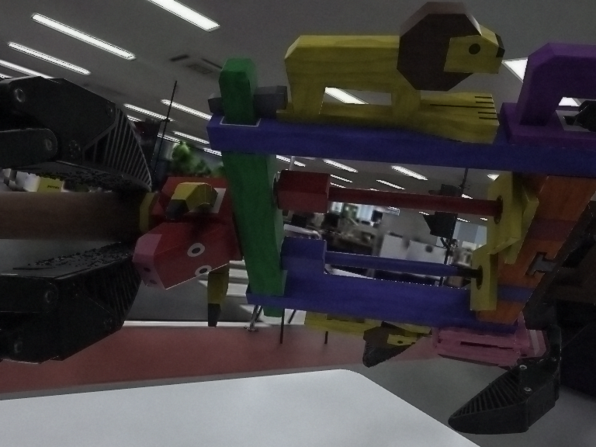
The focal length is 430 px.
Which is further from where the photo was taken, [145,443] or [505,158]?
[145,443]

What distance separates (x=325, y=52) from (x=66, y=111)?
78mm

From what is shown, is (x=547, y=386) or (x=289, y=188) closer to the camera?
(x=289, y=188)

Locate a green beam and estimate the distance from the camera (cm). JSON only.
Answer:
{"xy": [247, 193], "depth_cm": 16.4}

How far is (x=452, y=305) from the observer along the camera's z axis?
205 millimetres

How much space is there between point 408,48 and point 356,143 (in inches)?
1.28

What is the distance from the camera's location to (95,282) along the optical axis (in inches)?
5.58

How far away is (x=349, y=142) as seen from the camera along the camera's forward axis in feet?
0.455

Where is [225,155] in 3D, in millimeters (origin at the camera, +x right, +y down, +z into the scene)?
(-26, -24, 151)

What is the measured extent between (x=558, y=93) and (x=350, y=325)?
149 millimetres

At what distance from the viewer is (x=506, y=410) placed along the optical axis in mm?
289

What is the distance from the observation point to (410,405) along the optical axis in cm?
75.3

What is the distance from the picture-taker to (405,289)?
0.213 m

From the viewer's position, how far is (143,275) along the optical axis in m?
0.170

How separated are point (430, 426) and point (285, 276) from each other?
60.1cm

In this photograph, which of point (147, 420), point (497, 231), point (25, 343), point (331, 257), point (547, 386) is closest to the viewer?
point (25, 343)

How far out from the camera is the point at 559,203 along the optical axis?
0.142 m

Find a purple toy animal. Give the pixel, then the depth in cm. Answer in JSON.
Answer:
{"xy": [554, 65], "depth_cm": 11.6}

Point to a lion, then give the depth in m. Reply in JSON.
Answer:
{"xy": [440, 59], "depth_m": 0.119}

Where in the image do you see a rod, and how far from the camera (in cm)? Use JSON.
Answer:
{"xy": [302, 192], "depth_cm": 16.2}

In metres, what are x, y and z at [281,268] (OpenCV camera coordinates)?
(-0.008, 0.021, 0.201)
